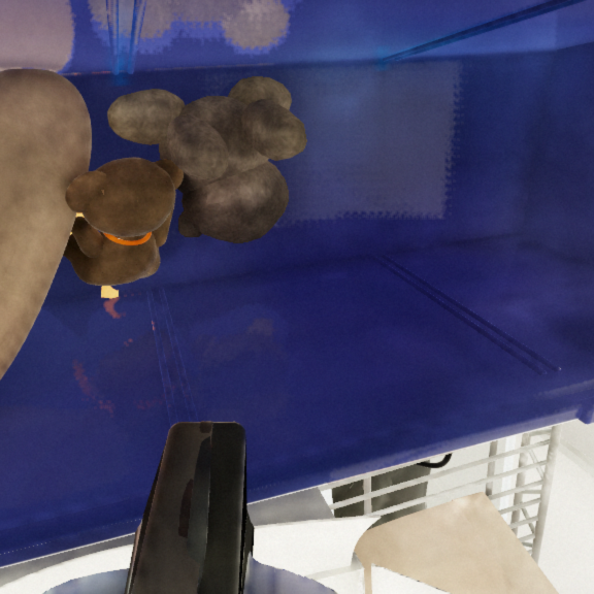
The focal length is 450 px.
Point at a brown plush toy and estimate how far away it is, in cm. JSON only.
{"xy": [109, 203], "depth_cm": 15.5}
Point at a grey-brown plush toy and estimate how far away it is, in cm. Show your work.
Position in the image: (256, 196)
Opposite edges: (203, 97), (221, 240)
Apparent size = √((221 − 203)² + (240 − 97)²) = 144 px
Physical size ≈ 5.6 cm
Depth = focal length × physical size / apparent size = 450 × 5.6 / 144 = 17.5 cm
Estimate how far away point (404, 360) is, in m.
0.164
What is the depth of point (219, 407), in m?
0.145
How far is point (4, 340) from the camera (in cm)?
13.8
